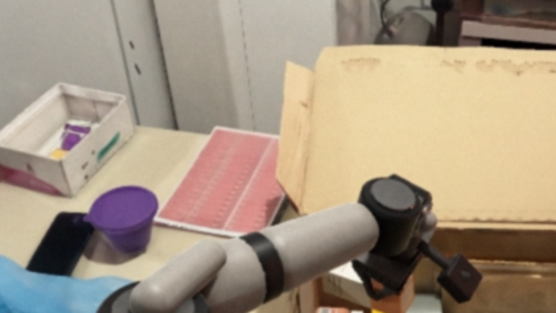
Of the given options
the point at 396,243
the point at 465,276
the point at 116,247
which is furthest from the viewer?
the point at 116,247

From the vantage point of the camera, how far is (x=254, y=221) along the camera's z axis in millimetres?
1432

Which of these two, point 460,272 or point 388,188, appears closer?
point 388,188

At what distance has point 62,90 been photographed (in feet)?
5.603

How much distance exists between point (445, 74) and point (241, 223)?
0.458 m

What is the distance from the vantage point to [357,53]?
1.306 metres

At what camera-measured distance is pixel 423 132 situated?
1180mm

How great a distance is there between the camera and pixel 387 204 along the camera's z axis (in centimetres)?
76.7

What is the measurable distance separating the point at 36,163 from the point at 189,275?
98.3 centimetres

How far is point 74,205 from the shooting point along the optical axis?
4.972ft

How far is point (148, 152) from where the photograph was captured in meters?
1.632

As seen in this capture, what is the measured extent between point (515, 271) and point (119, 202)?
68.9 cm

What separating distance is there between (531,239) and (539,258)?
4.0 centimetres

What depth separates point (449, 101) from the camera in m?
1.219

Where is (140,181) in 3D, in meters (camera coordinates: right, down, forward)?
(-0.270, 0.049, 1.558)

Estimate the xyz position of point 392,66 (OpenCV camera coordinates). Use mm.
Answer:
(190, -148, 1278)

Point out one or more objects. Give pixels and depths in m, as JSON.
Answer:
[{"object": "white open box", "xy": [41, 119], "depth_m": 1.672}]

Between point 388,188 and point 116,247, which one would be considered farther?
point 116,247
